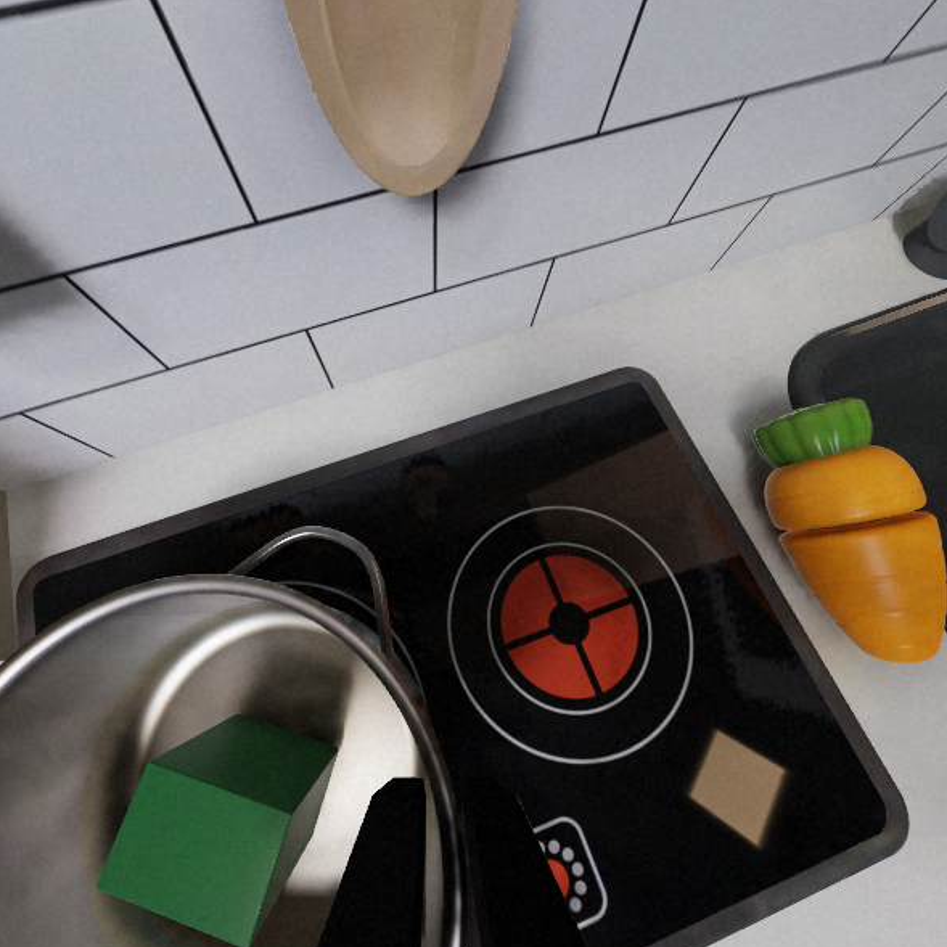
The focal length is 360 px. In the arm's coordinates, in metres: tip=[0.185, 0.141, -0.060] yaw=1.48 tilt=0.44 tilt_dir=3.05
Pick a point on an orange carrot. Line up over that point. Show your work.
Orange carrot: pixel (901, 597)
Going straight down, the gripper lands at: (440, 747)
Error right in the picture ≈ 0.142 m
Error up in the picture ≈ 0.050 m
Picture right, in the arm's axes = (cos(yaw), sin(yaw)) = (cos(1.48), sin(1.48)) = (0.091, 0.996)
Picture up, in the arm's axes = (-sin(yaw), cos(yaw)) = (-0.996, 0.091)
Move = error right × picture right + error up × picture up = 0.142 × (0.091, 0.996) + 0.050 × (-0.996, 0.091) = (-0.037, 0.146) m
New position = tip + move = (0.185, 0.141) + (-0.037, 0.146) = (0.148, 0.287) m
Length of the move = √((-0.037)² + 0.146²) = 0.151 m
Lined up already (within 0.02 m)? 0.151 ≥ 0.02, so no
